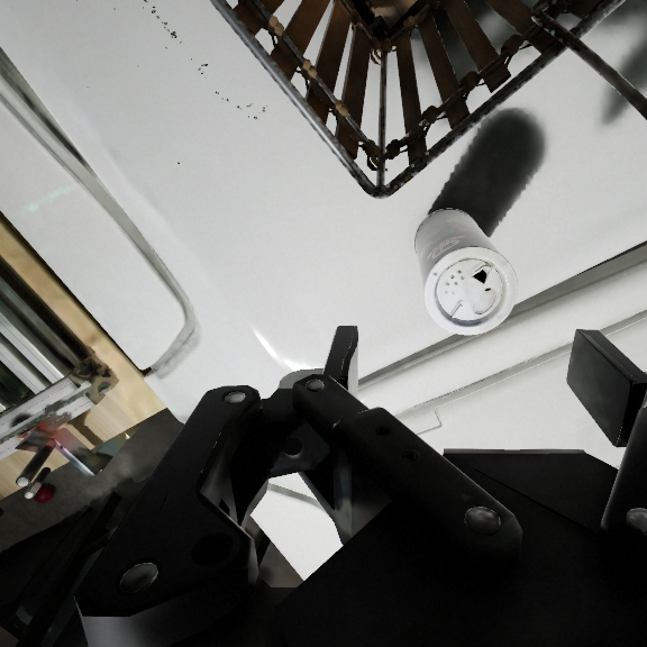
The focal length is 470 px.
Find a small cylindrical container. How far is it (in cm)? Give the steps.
Location: (465, 307)
Edges: (424, 301), (494, 244)
Apparent span = √((494 − 424)² + (301 − 244)²) = 90 px
True span ≈ 4.0 cm
Depth = focal length × true span ÷ apparent span = 470 × 4.0 ÷ 90 = 20.9 cm
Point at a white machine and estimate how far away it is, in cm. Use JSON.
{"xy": [5, 127], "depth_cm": 28.5}
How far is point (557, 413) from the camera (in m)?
0.317
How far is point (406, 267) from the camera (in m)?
0.292
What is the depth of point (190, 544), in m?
0.070
